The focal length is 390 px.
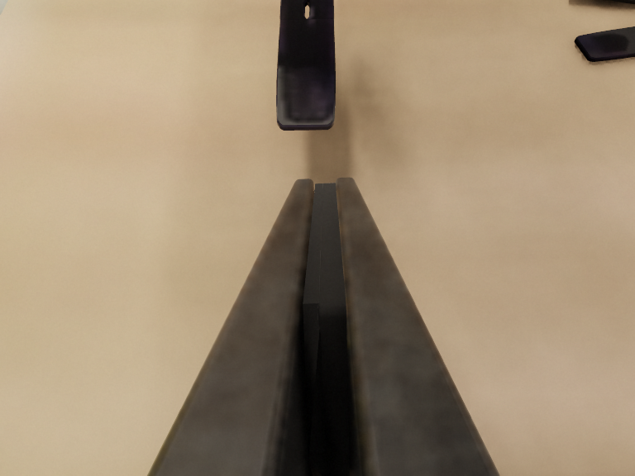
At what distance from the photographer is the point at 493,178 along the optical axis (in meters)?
0.167

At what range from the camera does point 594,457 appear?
4.76 inches

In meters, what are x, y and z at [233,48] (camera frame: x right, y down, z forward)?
(-0.044, -0.100, 0.204)

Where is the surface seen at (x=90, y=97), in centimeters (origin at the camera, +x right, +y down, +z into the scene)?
(-11.1, -6.8, 19.0)

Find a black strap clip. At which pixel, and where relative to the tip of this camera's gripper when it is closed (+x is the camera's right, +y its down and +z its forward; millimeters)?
(620, 39), offset (153, -102, 106)

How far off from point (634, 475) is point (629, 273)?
6.9cm

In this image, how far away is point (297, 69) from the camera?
0.420ft

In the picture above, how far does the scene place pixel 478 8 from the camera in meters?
0.216

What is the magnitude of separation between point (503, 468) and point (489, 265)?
0.222 feet

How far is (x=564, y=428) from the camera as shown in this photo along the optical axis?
0.409 feet

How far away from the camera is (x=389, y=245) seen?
153 mm

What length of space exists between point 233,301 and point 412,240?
0.073 m

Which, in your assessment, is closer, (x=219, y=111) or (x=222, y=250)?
(x=222, y=250)

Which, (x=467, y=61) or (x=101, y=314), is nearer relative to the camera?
(x=101, y=314)

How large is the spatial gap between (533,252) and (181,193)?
0.144 meters

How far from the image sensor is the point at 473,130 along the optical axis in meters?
0.178

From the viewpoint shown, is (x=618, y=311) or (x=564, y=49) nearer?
(x=618, y=311)

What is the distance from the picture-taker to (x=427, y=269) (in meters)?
0.149
